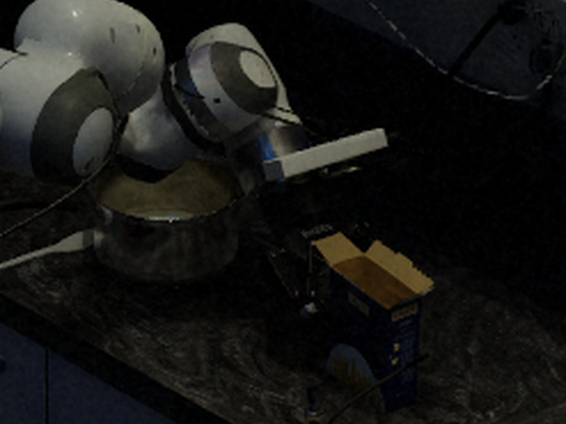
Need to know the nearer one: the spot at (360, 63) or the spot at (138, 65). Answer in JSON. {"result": "spot at (138, 65)"}
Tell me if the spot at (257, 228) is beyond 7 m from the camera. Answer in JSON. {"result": false}
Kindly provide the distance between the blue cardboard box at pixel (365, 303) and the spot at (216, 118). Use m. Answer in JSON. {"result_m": 0.25}
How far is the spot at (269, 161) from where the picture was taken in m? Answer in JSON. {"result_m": 4.29}
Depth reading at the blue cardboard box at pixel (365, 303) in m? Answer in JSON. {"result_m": 4.26}
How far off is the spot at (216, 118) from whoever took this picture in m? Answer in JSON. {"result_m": 4.29}
